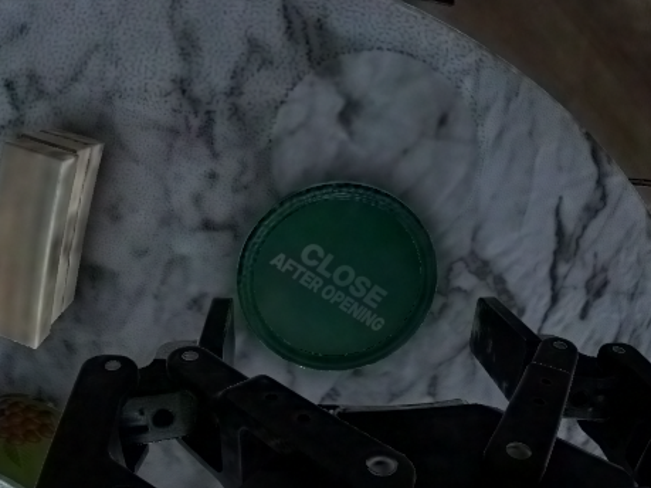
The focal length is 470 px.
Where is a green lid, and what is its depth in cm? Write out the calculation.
Location: (318, 294)
Endpoints: (236, 275), (437, 275)
Size in the image = 437 − 236 = 201 px
True size ≈ 8.7 cm
Depth = focal length × true size ÷ size in the image = 470 × 8.7 ÷ 201 = 20.3 cm
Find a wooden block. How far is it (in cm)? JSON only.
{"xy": [88, 192], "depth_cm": 18.2}
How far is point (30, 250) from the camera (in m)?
0.15
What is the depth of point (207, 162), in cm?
18.9
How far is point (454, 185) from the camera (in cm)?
19.6
